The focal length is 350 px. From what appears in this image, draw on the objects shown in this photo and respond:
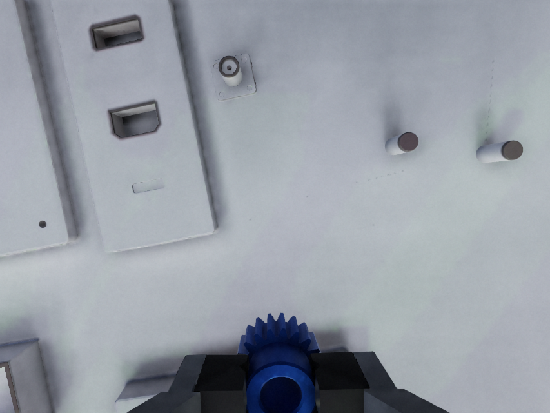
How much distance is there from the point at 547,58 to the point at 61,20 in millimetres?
207

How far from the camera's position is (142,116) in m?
0.16

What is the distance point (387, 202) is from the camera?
0.16 metres

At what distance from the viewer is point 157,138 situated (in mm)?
148

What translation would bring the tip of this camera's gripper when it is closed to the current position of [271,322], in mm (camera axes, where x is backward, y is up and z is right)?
(-3, 13, -2)

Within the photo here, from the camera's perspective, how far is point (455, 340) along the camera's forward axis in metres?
0.16

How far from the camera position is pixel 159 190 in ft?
0.49

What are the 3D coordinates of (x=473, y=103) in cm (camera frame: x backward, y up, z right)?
(-15.7, 4.5, 8.6)

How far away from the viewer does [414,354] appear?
6.48 inches

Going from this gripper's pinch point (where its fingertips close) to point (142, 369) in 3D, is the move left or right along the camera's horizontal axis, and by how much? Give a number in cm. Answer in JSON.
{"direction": "left", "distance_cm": 6.4}

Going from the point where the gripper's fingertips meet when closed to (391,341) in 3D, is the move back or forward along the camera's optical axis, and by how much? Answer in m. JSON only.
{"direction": "forward", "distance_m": 0.078}

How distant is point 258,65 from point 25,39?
10.1cm

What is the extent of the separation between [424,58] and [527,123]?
5.2cm

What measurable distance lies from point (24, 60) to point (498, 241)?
0.727 ft

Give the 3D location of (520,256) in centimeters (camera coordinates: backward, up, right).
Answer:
(-16.2, -2.2, 10.8)

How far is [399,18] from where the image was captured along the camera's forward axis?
154 mm

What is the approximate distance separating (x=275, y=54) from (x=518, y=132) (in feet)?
0.36

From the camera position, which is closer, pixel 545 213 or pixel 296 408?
pixel 296 408

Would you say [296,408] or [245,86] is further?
[245,86]

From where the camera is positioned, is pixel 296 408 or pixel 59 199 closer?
pixel 296 408

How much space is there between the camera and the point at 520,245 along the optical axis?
16.1 centimetres

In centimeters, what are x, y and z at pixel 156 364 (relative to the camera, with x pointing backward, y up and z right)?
(-16.4, -7.5, -5.7)

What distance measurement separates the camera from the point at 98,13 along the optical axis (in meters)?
0.14

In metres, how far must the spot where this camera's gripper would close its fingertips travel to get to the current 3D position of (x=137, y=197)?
0.10
